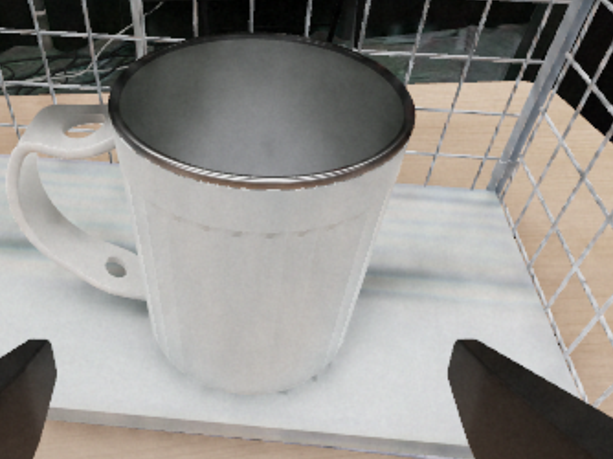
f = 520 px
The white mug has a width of 11 cm.
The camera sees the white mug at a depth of 19 cm.
